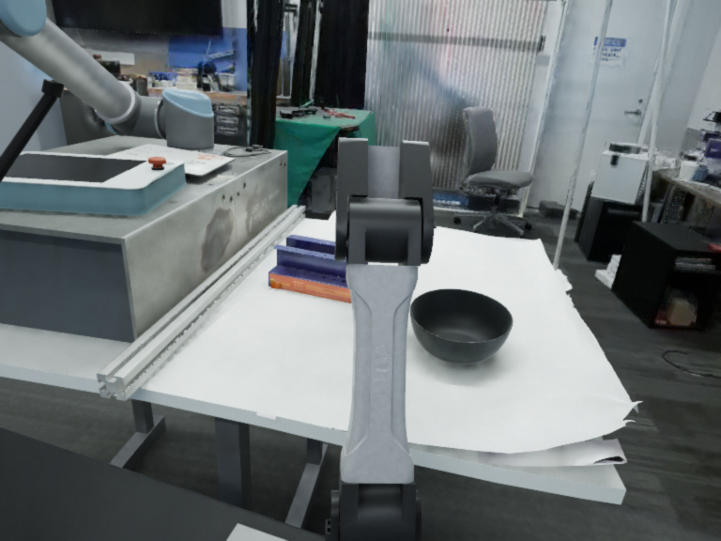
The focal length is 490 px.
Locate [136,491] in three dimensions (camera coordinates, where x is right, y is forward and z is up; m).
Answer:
(-0.278, 0.608, -0.275)

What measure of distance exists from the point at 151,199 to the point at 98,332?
235 millimetres

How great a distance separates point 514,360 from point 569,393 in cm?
14.1

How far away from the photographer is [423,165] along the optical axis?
0.471 m

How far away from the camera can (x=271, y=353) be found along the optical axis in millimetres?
801

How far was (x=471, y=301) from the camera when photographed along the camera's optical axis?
0.888m

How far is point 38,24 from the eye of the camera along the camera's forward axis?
83.3 cm

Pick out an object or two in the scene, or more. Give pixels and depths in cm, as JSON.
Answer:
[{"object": "black bowl", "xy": [457, 324], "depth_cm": 89.5}, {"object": "control pendant", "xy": [117, 182], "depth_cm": 78.7}]

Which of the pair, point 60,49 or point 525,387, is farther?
point 60,49

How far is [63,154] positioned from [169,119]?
27.9 cm

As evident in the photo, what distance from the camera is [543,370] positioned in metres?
0.740

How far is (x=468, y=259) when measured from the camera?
4.030ft

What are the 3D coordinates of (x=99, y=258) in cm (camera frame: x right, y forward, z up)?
(-39.7, 74.6, 1.8)

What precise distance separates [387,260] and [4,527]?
20.89 inches

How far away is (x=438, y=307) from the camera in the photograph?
0.894 metres

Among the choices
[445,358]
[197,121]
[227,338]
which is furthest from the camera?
[197,121]

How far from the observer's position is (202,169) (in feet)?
3.369

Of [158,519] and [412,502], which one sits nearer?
[412,502]
